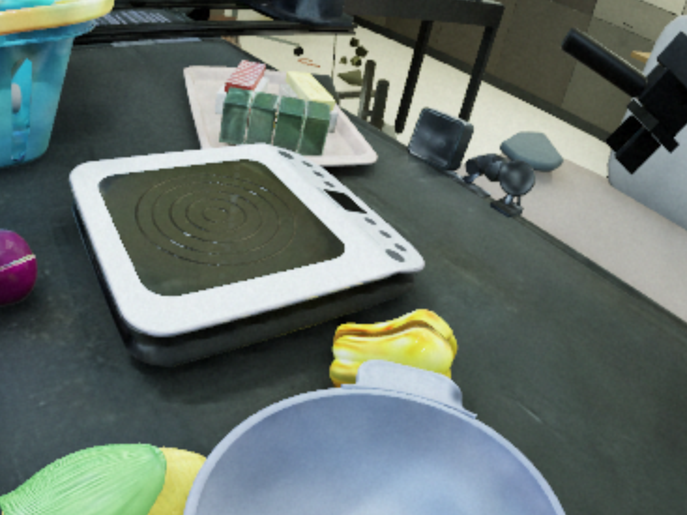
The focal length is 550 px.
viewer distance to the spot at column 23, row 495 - 140 millimeters
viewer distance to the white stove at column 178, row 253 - 263 millimeters
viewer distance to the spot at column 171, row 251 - 262 millimeters
